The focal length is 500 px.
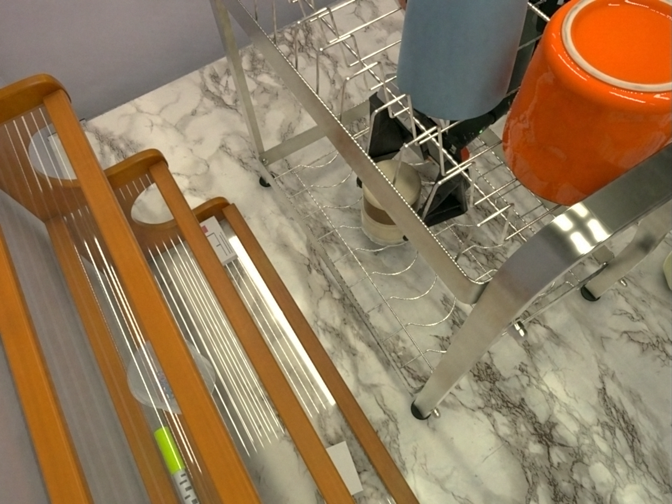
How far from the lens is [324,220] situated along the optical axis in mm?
701

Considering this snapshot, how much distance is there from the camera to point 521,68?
0.47 m

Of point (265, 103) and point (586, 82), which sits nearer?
point (586, 82)

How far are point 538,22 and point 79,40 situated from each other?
2.145 ft

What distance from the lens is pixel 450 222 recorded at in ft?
2.25

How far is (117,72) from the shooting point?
2.730 feet

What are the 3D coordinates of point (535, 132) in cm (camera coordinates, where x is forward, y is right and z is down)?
(27.5, 11.0, -6.6)

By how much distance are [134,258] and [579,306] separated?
0.53 m

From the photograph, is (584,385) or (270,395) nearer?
(270,395)

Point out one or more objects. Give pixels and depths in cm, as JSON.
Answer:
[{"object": "metal dish rack", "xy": [595, 226], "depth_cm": 20.9}]

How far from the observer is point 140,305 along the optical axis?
340mm

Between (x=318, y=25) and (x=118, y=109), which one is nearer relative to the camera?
(x=118, y=109)

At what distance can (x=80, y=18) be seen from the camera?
2.411 feet

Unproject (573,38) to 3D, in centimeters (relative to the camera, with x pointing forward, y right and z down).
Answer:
(24.7, 11.8, -10.6)

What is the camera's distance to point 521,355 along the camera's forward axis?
600mm

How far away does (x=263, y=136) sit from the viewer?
77.5 cm

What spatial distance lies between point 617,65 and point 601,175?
0.06 m

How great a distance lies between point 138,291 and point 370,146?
33.6cm
